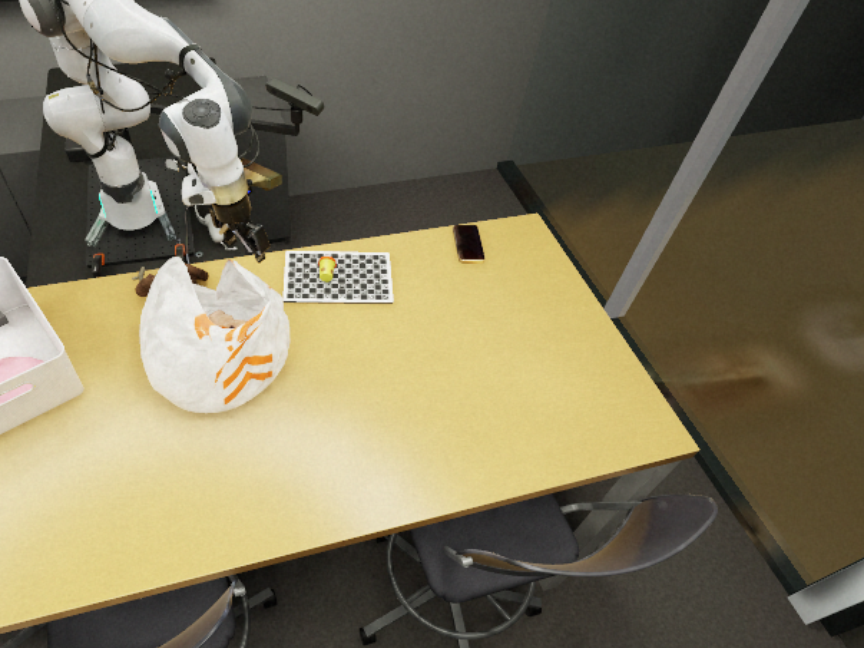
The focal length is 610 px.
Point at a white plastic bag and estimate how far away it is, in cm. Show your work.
Location: (198, 369)
Opposite edges: (140, 334), (289, 334)
Size in the image = 289 - 140 = 149 px
True size: about 33.5 cm
Distance = focal length * true size / size in the image = 610 * 33.5 / 149 = 137.1 cm
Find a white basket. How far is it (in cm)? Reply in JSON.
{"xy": [33, 339], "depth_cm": 152.1}
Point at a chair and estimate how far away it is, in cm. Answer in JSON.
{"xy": [522, 552], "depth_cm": 157.5}
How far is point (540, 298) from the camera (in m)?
1.716
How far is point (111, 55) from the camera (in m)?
1.167
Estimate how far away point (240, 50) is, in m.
2.798
